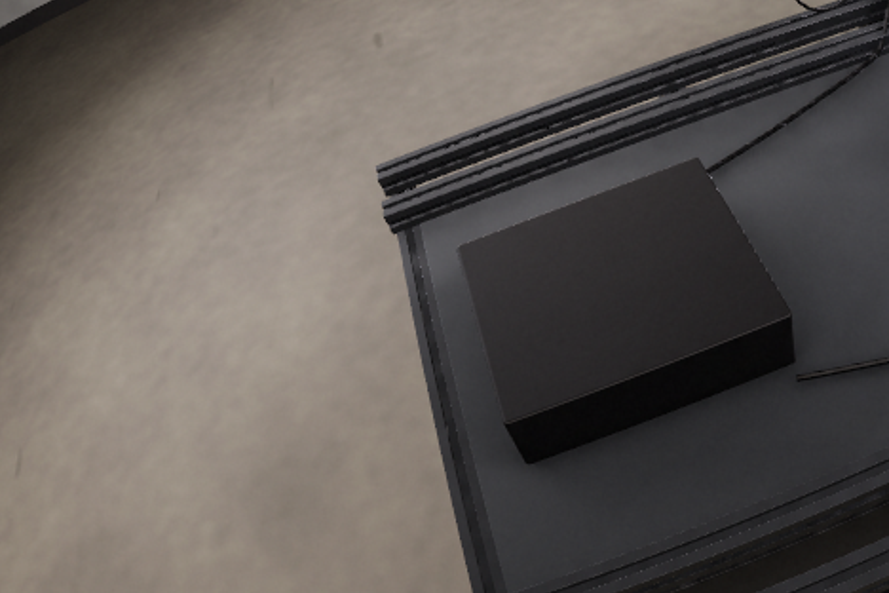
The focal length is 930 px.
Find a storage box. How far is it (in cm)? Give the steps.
Position in the image: (646, 251)
Opposite edges: (484, 358), (757, 256)
Size in pixels = sqrt((757 - 484)**2 + (358 - 256)**2) = 291 px
Physical size ~ 25.9 cm
Distance = focal length * physical size / size in pixels = 930 * 25.9 / 291 = 82.8 cm
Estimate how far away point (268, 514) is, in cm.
172.3
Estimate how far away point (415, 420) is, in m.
1.807
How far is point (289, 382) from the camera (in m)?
1.955
